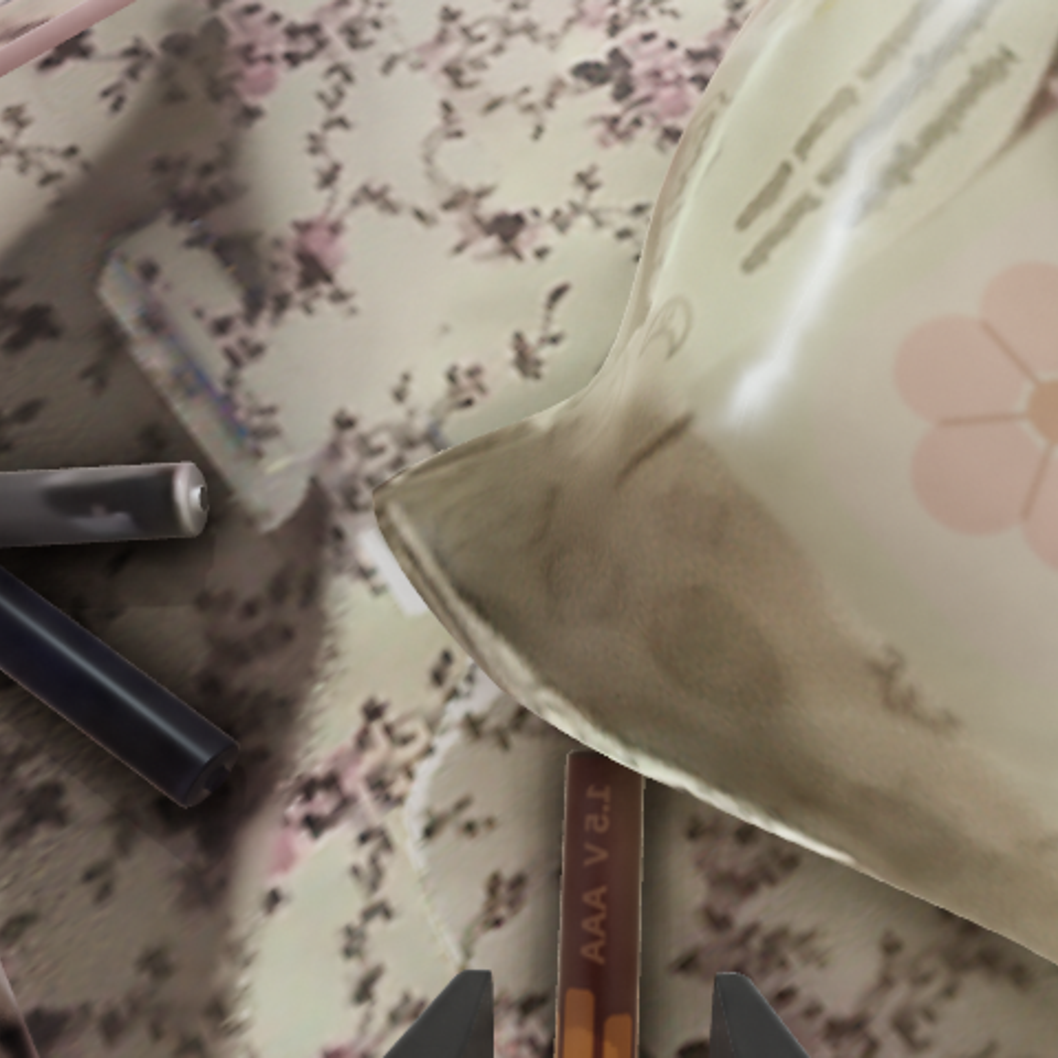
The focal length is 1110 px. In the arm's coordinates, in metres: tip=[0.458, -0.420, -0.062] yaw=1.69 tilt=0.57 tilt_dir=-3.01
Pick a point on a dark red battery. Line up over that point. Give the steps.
Dark red battery: pixel (583, 959)
Where the gripper would land: (607, 980)
Gap right in the picture ≈ -0.003 m
Gap up in the picture ≈ 0.002 m
Picture right, in the arm's axes = (cos(yaw), sin(yaw)) = (cos(1.69), sin(1.69)) = (-0.119, 0.993)
Picture up, in the arm's axes = (-sin(yaw), cos(yaw)) = (-0.993, -0.119)
Move = gap right × picture right + gap up × picture up = -0.003 × (-0.119, 0.993) + 0.002 × (-0.993, -0.119) = (-0.002, -0.003) m
Goal = tip + move = (0.458, -0.420) + (-0.002, -0.003) = (0.456, -0.423) m
Length of the move = √((-0.002)² + (-0.003)²) = 0.004 m
Lined up to begin with (within 0.02 m)? 0.004 < 0.02, so yes
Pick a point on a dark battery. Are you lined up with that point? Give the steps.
Dark battery: pixel (95, 699)
Where the gripper would land: (607, 980)
Gap right in the picture ≈ -0.065 m
Gap up in the picture ≈ 0.032 m
Picture right, in the arm's axes = (cos(yaw), sin(yaw)) = (cos(1.69), sin(1.69)) = (-0.119, 0.993)
Picture up, in the arm's axes = (-sin(yaw), cos(yaw)) = (-0.993, -0.119)
Move = gap right × picture right + gap up × picture up = -0.065 × (-0.119, 0.993) + 0.032 × (-0.993, -0.119) = (-0.024, -0.068) m
Goal = tip + move = (0.458, -0.420) + (-0.024, -0.068) = (0.434, -0.488) m
Length of the move = √((-0.024)² + (-0.068)²) = 0.072 m
Lined up (within 0.02 m)? 0.072 ≥ 0.02, so no
